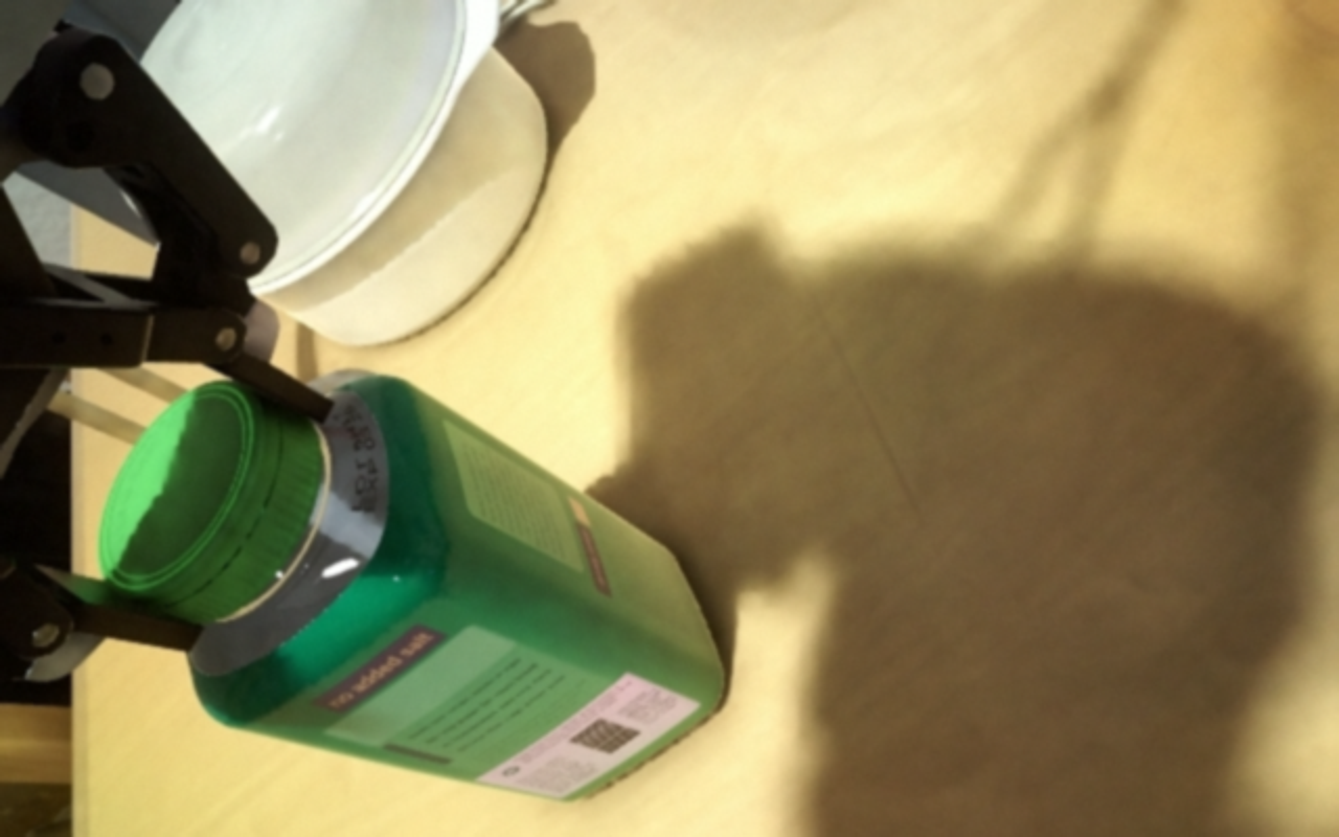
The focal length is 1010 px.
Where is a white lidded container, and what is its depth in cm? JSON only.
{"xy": [432, 218], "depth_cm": 48.8}
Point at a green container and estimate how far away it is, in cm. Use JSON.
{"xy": [480, 658], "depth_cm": 27.5}
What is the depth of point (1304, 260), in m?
0.32
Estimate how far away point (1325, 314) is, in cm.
31.2
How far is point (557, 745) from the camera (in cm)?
32.8
